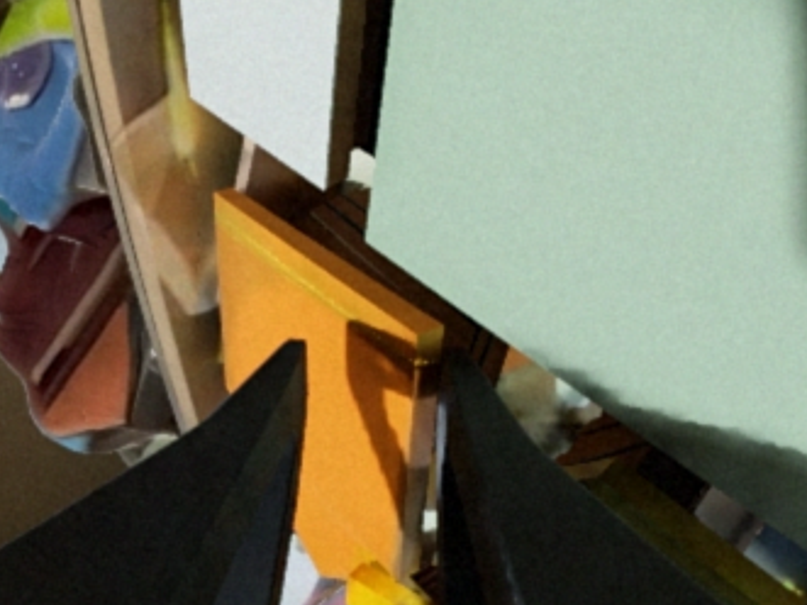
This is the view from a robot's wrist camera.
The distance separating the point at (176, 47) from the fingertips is 7.9 centimeters.
